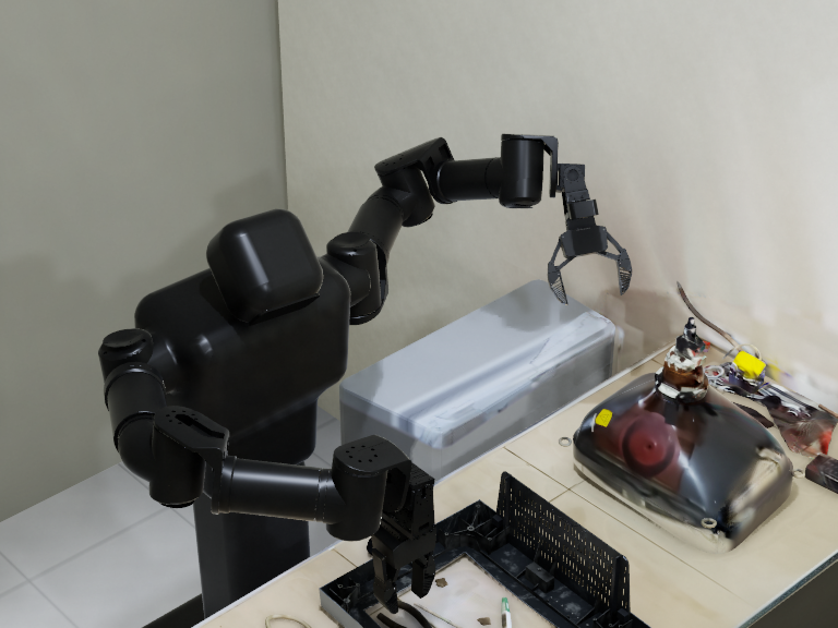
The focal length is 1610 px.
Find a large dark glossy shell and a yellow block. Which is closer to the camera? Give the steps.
Large dark glossy shell: at (705, 497), depth ≈ 260.8 cm
Yellow block: at (752, 370), depth ≈ 297.9 cm
Comparison: 260.8 < 297.9
Answer: large dark glossy shell
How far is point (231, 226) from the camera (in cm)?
247.0
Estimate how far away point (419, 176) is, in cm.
298.2
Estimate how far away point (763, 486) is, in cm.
265.9
